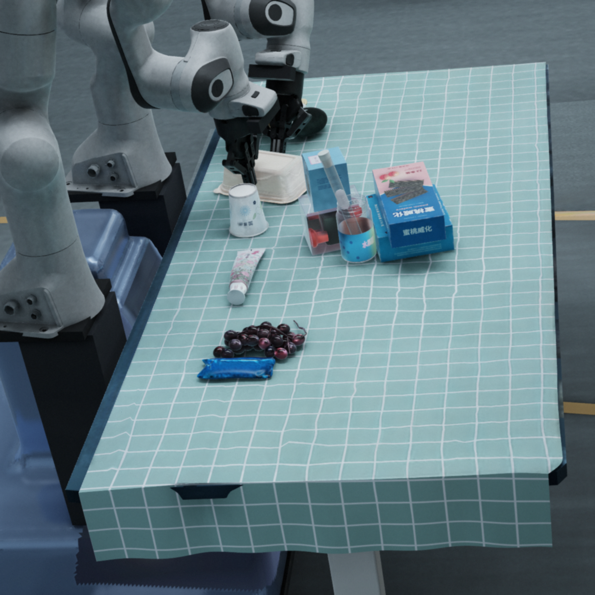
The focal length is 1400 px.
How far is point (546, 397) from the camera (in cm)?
208.6
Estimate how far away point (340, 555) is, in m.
2.33
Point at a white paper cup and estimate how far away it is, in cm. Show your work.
Location: (240, 217)
Edges: (248, 183), (249, 236)
Size in the image = sqrt((249 - 248)^2 + (236 - 183)^2) = 53 px
Physical size ≈ 10.2 cm
Distance from the camera = focal length * physical size / size in the image = 1400 * 10.2 / 53 = 269.4 cm
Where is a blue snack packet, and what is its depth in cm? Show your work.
Location: (214, 368)
Edges: (203, 368), (273, 367)
Size in the image = sqrt((273 - 203)^2 + (368 - 367)^2) = 70 px
Physical size ≈ 11.3 cm
Distance from the camera = focal length * physical size / size in the image = 1400 * 11.3 / 70 = 226.0 cm
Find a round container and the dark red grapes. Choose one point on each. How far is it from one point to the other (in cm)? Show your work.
Round container: at (348, 222), depth ≈ 245.0 cm
Dark red grapes: at (267, 332), depth ≈ 228.7 cm
Offset in the image plane ≈ 23.3 cm
Depth offset = 245.0 - 228.7 = 16.3 cm
Distance = sqrt(offset in the image plane^2 + depth offset^2) = sqrt(23.3^2 + 16.3^2) = 28.4 cm
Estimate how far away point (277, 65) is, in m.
2.74
